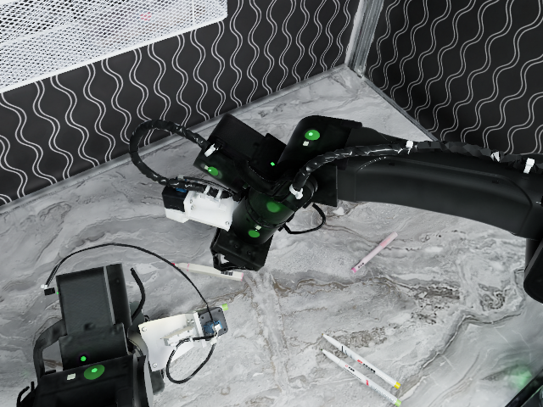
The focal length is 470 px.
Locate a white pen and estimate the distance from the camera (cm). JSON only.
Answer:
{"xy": [239, 276], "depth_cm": 75.0}

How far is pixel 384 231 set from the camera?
2.752 feet

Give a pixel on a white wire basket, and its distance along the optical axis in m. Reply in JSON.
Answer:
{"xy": [34, 79], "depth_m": 0.555}

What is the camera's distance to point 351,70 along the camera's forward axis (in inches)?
44.65

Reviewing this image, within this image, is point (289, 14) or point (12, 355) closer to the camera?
point (12, 355)

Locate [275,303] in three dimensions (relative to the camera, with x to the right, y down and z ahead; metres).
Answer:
(0.006, 0.160, 0.741)

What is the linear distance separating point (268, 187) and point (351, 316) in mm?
366

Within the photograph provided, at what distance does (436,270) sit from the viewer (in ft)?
2.626

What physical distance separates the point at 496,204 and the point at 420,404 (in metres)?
0.399

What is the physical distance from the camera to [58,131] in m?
0.803

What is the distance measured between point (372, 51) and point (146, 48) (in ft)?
1.854

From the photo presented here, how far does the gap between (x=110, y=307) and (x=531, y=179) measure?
366mm

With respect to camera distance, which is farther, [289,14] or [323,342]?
[289,14]

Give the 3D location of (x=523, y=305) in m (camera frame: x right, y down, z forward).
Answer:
(0.419, 0.170, 0.775)

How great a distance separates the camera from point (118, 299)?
411 mm

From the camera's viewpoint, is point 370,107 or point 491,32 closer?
point 491,32

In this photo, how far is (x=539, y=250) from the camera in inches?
15.42

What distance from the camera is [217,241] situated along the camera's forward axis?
0.553 meters

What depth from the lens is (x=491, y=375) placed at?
703 millimetres
